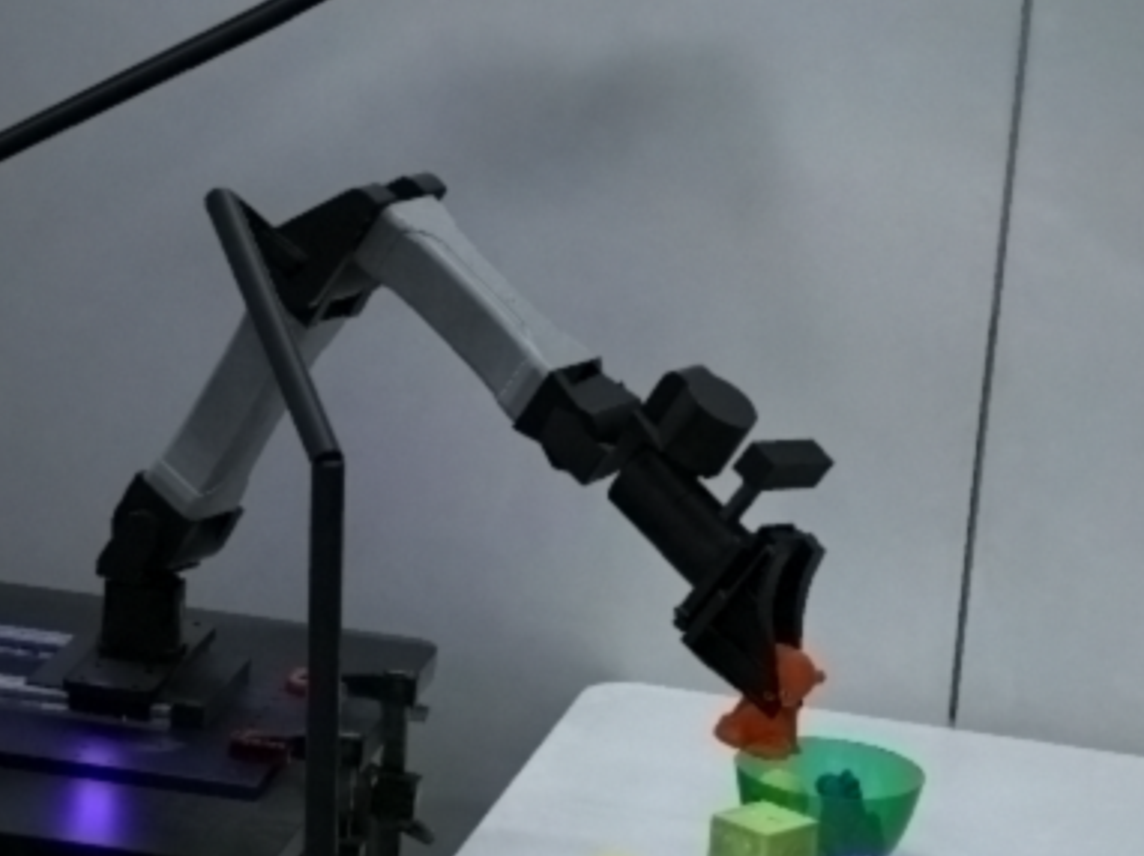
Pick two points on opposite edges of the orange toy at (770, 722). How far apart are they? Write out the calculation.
Actual size ≈ 7.9 cm
Opposite edges: (747, 753), (814, 665)
Apparent size = sqrt((814 - 747)^2 + (753 - 665)^2) = 111 px
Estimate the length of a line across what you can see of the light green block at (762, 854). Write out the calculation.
Actual size ≈ 7.6 cm
Opposite edges: (707, 854), (816, 854)
Apparent size = 816 - 707 = 109 px
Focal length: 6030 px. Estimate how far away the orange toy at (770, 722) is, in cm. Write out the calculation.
Depth = focal length * actual size / apparent size = 6030 * 7.9 / 111 = 429.2 cm
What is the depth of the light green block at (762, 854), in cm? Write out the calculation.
Depth = focal length * actual size / apparent size = 6030 * 7.6 / 109 = 420.4 cm
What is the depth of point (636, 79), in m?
5.065
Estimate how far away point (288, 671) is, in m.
4.718
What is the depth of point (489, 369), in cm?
436.0
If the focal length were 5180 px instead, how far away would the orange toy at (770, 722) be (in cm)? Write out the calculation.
Depth = focal length * actual size / apparent size = 5180 * 7.9 / 111 = 368.7 cm
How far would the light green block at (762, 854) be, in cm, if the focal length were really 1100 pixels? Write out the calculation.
Depth = focal length * actual size / apparent size = 1100 * 7.6 / 109 = 76.7 cm
